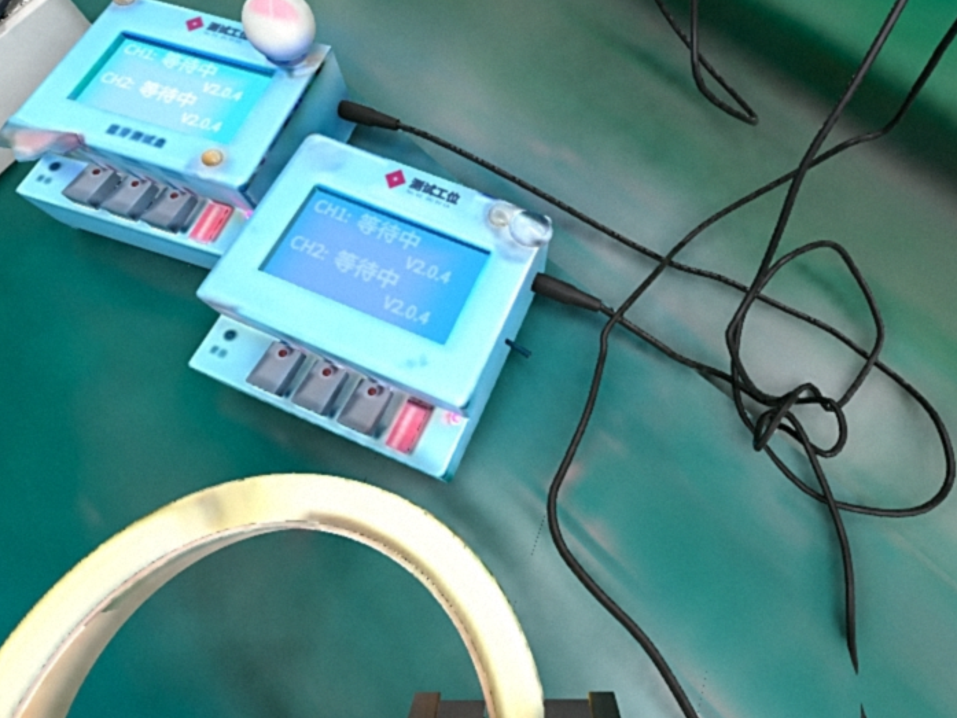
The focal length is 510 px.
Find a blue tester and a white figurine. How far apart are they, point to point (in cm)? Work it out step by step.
Blue tester: pixel (405, 306), depth: about 17.4 cm
White figurine: pixel (284, 41), depth: about 18.7 cm
Difference in the image plane: about 10.9 cm
Depth difference = 18.7 - 17.4 = 1.3 cm
Distance = sqrt(difference in the image plane^2 + depth difference^2) = sqrt(10.9^2 + 1.3^2) = 11.0 cm
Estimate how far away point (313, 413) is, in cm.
17.5
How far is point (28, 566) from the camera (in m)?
0.184
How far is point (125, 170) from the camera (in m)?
0.205
